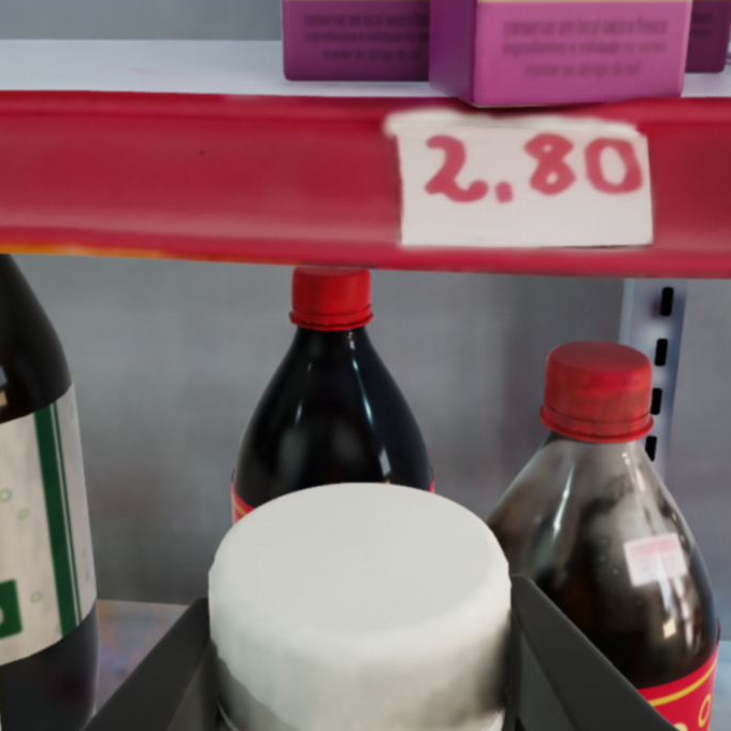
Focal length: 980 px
Q: Distance of the point at (59, 391) from the lens?
A) 64.3 cm
B) 43.5 cm
A: B
Q: How much is the distance from the point at (174, 647) to the point at (443, 0)?
A) 16.4 cm
B) 7.7 cm
A: A
Q: The point at (174, 647) or the point at (396, 13), farther from camera?
A) the point at (174, 647)
B) the point at (396, 13)
A: B
Q: Can you estimate how far the point at (358, 27) is from the point at (59, 391)?
A) 14.8 cm
B) 70.9 cm
C) 42.1 cm
D) 25.0 cm
A: D
Q: How much distance lies between the point at (396, 13) and the point at (276, 672), point to point?
A) 10.2 cm
B) 19.7 cm
A: B
Q: Would the point at (443, 0) be more than 30 cm from the camera in this shot?
A) No
B) Yes
A: A
Q: camera distance: the point at (526, 547) less than the point at (358, 27)?
A) Yes
B) No
A: B
Q: Depth to the point at (276, 672), please.
A) 14.7 cm
B) 8.7 cm
C) 24.7 cm
A: B
